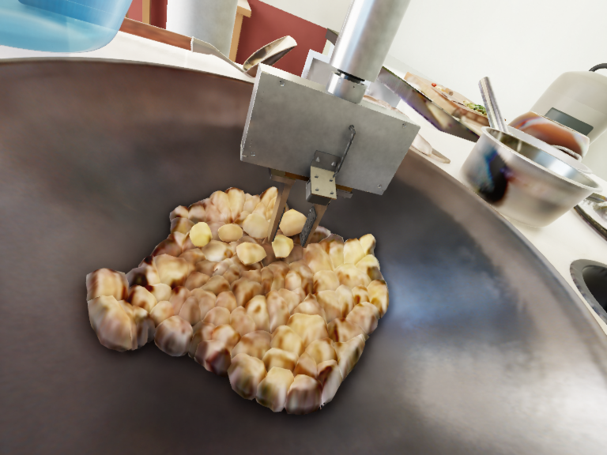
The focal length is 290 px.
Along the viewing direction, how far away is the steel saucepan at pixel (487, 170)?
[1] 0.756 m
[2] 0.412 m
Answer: 2
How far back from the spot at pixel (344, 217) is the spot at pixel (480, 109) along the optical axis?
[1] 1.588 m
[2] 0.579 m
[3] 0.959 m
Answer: 2
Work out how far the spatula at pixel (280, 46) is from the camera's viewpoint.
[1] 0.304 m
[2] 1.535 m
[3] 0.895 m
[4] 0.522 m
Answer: 4
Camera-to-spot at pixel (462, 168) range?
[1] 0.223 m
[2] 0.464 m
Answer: 2
